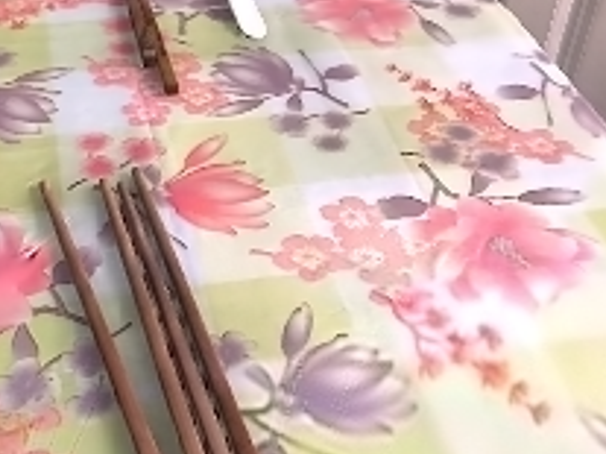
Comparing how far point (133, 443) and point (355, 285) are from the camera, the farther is point (355, 285).
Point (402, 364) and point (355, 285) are 4.6 centimetres apart.
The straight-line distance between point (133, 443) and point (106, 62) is 26.4 centimetres.
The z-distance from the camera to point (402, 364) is 37.3 centimetres.
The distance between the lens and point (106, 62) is 51.9 centimetres.
